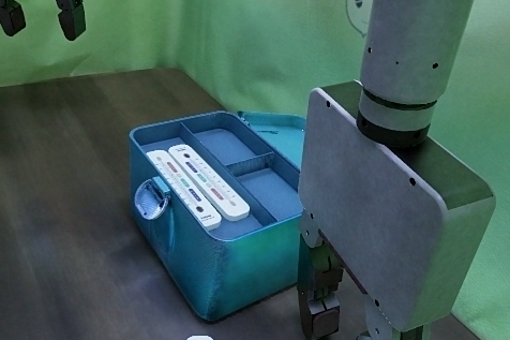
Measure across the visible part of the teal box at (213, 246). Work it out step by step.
Physical span ≈ 21.0 cm
Edges: (130, 202), (288, 285)
Span in the image = √((288 - 130)² + (285 - 202)²) = 178 px
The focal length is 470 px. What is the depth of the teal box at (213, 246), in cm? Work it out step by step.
Depth = focal length × physical span / span in the image = 470 × 21.0 / 178 = 55.4 cm
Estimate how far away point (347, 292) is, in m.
0.582
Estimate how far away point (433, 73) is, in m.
0.276
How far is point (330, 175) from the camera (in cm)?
38.3
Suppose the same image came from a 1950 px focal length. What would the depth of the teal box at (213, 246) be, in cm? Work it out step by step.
Depth = focal length × physical span / span in the image = 1950 × 21.0 / 178 = 230.1 cm
